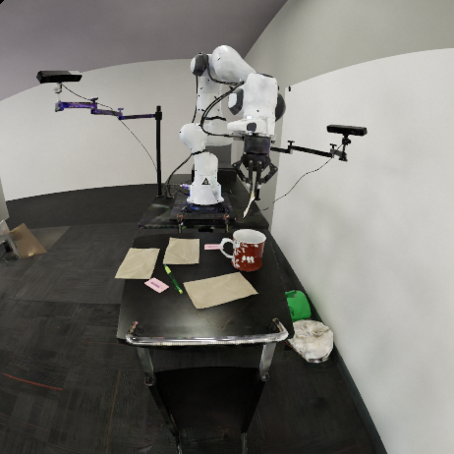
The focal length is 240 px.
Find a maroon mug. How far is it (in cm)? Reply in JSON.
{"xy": [246, 260], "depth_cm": 66.3}
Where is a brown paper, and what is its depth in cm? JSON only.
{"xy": [219, 286], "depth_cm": 60.6}
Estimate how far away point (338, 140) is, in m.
1.345
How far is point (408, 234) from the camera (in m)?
0.859
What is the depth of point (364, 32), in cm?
79.6
